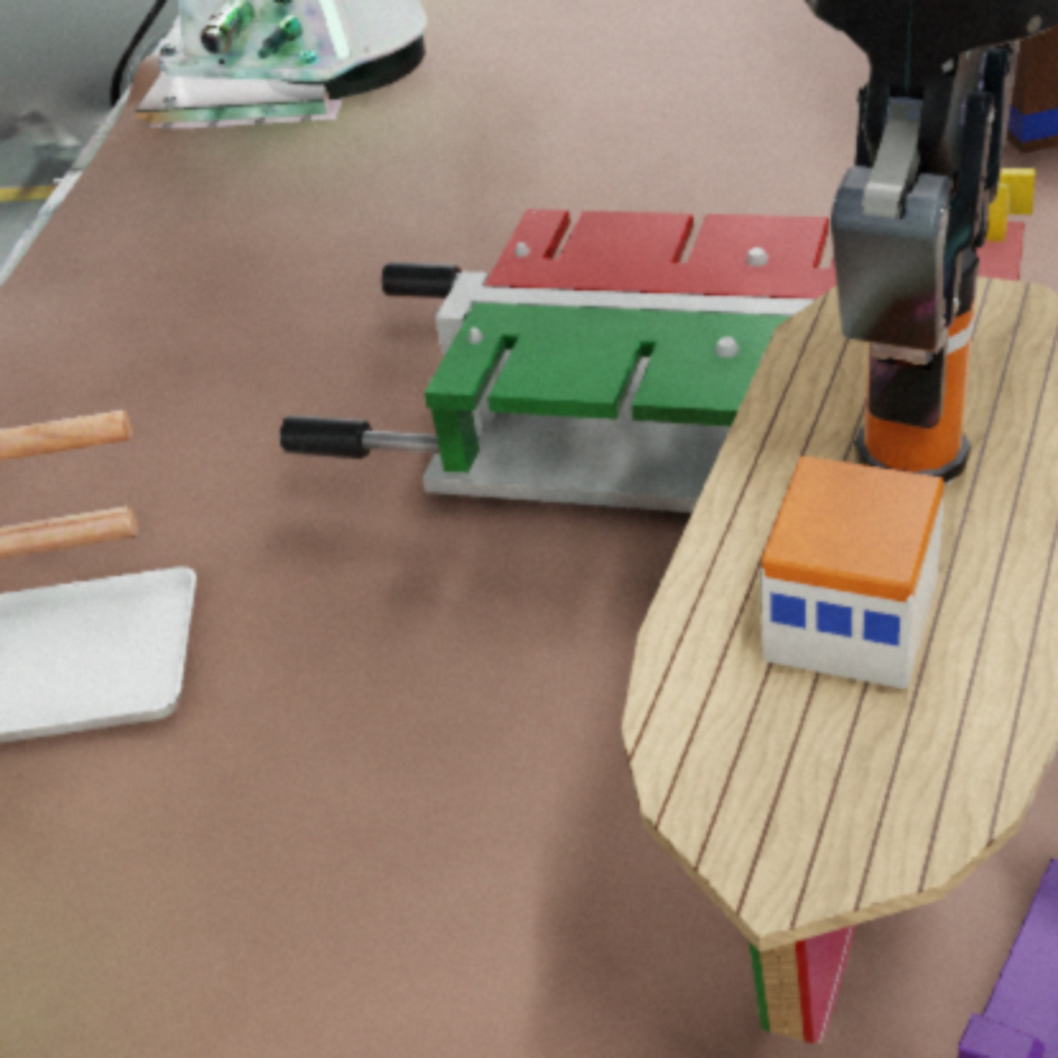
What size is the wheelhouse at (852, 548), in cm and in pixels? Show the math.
Physical size ≈ 6.0 cm
Edge pixels: (828, 672), (869, 466)
Apparent size = √((869 - 828)² + (672 - 466)²) = 210 px
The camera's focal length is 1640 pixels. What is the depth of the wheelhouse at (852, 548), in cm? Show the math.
Distance from the camera = focal length × physical size / apparent size = 1640 × 6.0 / 210 = 46.9 cm
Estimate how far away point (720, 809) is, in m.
0.438
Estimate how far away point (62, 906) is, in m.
0.711
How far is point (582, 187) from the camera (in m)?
1.176
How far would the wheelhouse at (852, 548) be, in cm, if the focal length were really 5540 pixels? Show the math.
Distance from the camera = focal length × physical size / apparent size = 5540 × 6.0 / 210 = 158.3 cm
